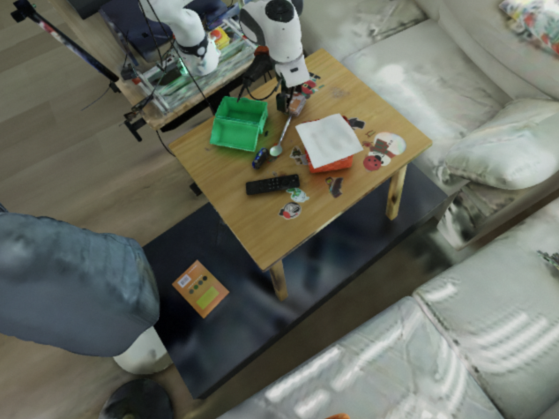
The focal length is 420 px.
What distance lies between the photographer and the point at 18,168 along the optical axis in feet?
8.188

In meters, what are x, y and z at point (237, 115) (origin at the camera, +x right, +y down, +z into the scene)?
(-0.128, -0.291, 1.284)

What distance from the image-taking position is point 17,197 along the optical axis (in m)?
2.408

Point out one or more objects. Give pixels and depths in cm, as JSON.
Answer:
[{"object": "green lunch box", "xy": [247, 128], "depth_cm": 122.7}, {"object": "flowered pillow", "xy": [553, 15], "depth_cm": 162.0}]

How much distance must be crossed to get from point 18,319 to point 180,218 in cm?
132.7

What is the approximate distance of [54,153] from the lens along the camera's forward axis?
2511 mm

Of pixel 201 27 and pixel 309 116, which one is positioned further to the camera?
pixel 201 27

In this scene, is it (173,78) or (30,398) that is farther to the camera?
(30,398)

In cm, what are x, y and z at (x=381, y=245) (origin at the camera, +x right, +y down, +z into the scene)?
(39.7, 13.9, 161.2)

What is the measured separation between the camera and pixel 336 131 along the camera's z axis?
3.646 feet

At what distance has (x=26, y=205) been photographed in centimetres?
237.7

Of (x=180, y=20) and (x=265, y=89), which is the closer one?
(x=265, y=89)

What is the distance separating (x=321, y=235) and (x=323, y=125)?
0.630 meters

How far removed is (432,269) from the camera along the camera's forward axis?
6.388ft

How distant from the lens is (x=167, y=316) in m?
1.599

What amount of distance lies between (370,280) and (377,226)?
1.358ft

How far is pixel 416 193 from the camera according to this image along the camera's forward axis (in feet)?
5.530

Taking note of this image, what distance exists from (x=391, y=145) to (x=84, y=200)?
1.824 metres
